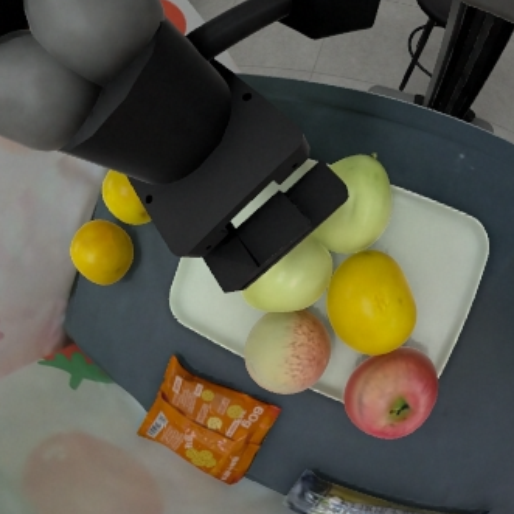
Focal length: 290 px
The red apple @ (412,392) — depth? Tell me briefly. About 18.1 cm.
Of the yellow fruit @ (364,306) and the orange snack bag @ (224,424), which lies nearer to the camera? Tell me briefly. The nearer one is the yellow fruit.
To grasp the peach @ (284,368), what opening width is needed? Tell me briefly. Something like 7.7 cm.
